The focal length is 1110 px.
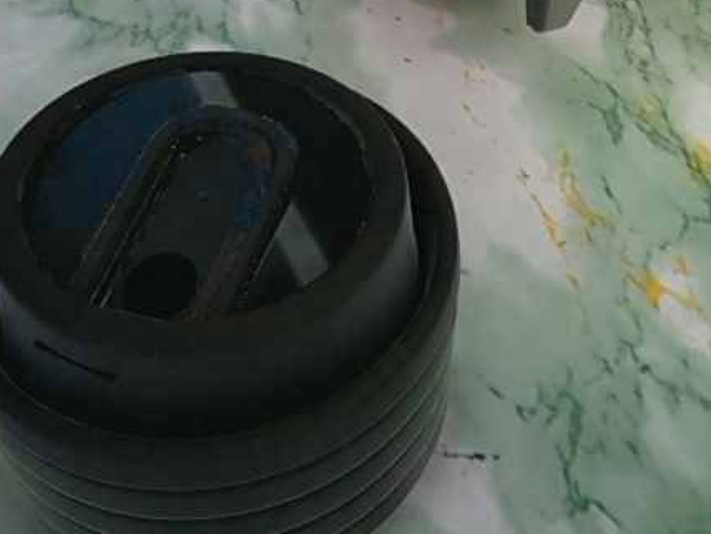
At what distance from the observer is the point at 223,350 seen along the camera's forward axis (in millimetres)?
173

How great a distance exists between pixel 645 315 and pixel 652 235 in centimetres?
2.4

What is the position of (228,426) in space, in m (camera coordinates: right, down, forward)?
(-0.020, 0.025, 0.187)

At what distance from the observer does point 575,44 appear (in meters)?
0.310

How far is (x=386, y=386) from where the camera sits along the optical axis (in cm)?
18.6

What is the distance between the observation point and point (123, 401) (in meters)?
0.183

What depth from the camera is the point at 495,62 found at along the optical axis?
306 mm

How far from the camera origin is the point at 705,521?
0.736 feet

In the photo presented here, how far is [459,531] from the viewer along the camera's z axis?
22.5 centimetres

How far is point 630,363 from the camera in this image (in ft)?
0.809

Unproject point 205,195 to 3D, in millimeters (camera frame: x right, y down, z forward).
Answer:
(-26, -13, 197)

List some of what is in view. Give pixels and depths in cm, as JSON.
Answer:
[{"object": "black cup lid", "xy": [281, 257], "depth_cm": 18.8}]
